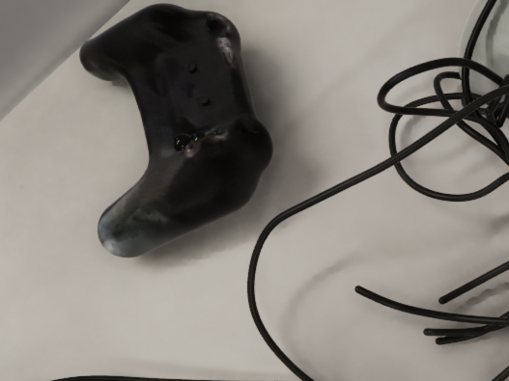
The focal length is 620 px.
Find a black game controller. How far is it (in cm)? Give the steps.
Location: (182, 109)
Endpoints: (166, 2), (189, 232)
Span in pixels = √((189 - 166)² + (232 - 2)²) = 231 px
Physical span ≈ 13.5 cm
Depth = focal length × physical span / span in pixels = 620 × 13.5 / 231 = 36.2 cm
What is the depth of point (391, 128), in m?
0.359
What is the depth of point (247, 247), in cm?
36.2
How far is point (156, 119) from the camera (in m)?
0.350
